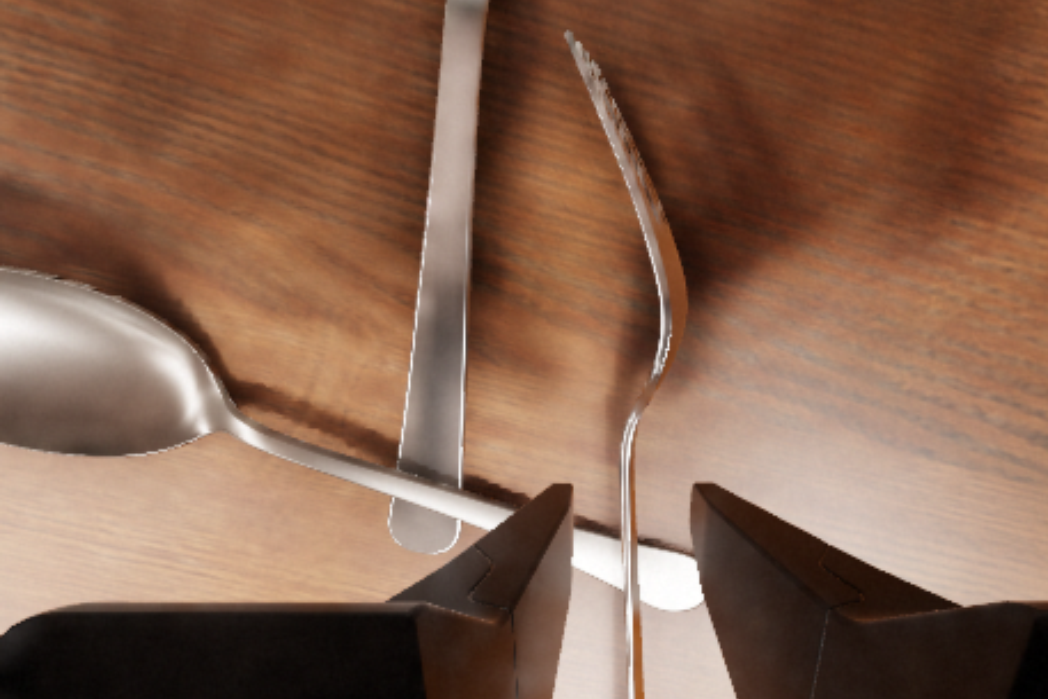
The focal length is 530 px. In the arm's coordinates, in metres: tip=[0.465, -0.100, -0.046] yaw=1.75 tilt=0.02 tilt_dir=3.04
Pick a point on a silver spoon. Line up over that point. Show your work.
Silver spoon: pixel (76, 333)
Going straight down, the gripper lands at: (627, 484)
Gap right in the image ≈ -0.120 m
Gap up in the image ≈ 0.034 m
Image right, in the arm's axes = (cos(yaw), sin(yaw)) = (cos(1.75), sin(1.75)) = (-0.178, 0.984)
Image up, in the arm's axes = (-sin(yaw), cos(yaw)) = (-0.984, -0.178)
Move = gap right × image right + gap up × image up = -0.120 × (-0.178, 0.984) + 0.034 × (-0.984, -0.178) = (-0.012, -0.124) m
Goal = tip + move = (0.465, -0.100) + (-0.012, -0.124) = (0.453, -0.224) m
Distance to move = √((-0.012)² + (-0.124)²) = 0.125 m
Lined up before moving (within 0.02 m)? 0.125 ≥ 0.02, so no
